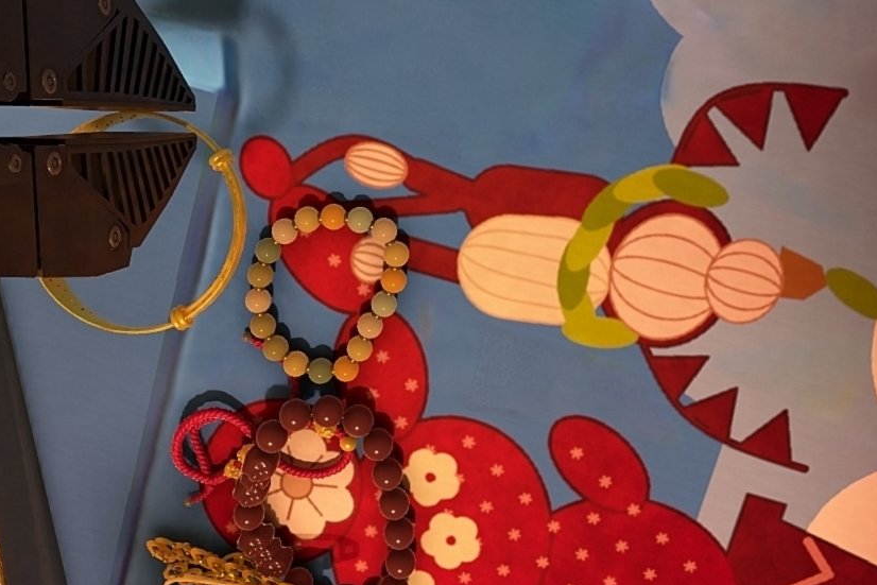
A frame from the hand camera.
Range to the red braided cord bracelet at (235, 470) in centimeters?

It's about 26.5 centimeters away.

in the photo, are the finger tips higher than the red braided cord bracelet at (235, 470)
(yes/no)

Yes.

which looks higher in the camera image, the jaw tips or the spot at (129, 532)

The jaw tips are higher in the camera image.

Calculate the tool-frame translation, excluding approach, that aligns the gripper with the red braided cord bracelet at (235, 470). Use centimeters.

Needs 0.4 centimeters to the right and 12.9 centimeters down to point at the red braided cord bracelet at (235, 470).

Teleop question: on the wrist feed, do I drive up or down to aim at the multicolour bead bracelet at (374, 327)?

Down, toward the multicolour bead bracelet at (374, 327).

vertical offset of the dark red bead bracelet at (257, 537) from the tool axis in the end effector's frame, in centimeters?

The up/down offset of the dark red bead bracelet at (257, 537) from the tool axis, in the tool frame, is 15.2 centimeters down.

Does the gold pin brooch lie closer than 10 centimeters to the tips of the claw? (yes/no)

no

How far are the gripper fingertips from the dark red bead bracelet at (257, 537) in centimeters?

Looks like 15.9 centimeters.

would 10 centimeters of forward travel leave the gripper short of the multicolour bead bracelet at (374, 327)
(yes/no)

no

